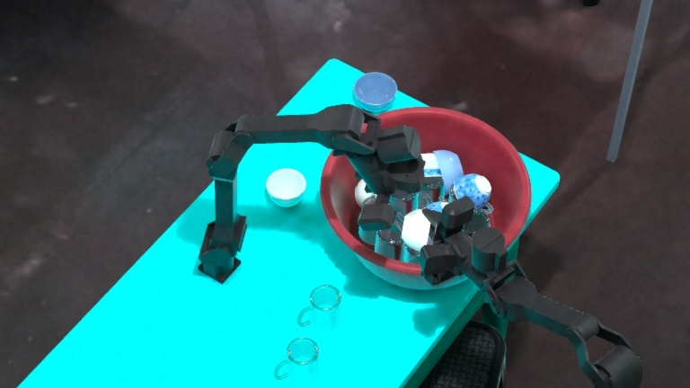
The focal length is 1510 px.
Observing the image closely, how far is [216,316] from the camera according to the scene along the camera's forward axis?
2.982 metres

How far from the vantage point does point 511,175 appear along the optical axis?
304.7cm

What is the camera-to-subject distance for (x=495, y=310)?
2.649 meters

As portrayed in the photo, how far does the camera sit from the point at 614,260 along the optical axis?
12.795 feet

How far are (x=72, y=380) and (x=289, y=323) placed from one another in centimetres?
43.4

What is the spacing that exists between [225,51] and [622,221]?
1.239 metres

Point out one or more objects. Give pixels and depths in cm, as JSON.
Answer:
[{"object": "white bowl", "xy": [415, 240], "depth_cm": 278.9}, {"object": "light blue bowl", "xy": [372, 88], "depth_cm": 334.0}, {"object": "clear glass mug", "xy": [306, 372], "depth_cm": 285.3}]

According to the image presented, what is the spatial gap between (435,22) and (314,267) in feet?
5.089

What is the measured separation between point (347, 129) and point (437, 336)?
561mm

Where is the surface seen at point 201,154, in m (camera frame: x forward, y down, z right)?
(4.115, -0.109, -0.392)

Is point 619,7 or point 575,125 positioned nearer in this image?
point 575,125

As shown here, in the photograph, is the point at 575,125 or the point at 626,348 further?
the point at 575,125

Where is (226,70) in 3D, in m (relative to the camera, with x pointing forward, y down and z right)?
(4.304, -0.353, -0.338)

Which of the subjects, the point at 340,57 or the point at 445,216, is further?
the point at 340,57

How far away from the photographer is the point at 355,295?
3.014 m

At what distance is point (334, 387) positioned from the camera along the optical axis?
2.883 metres

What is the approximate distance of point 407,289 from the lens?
9.915 ft

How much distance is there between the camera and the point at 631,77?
12.554ft
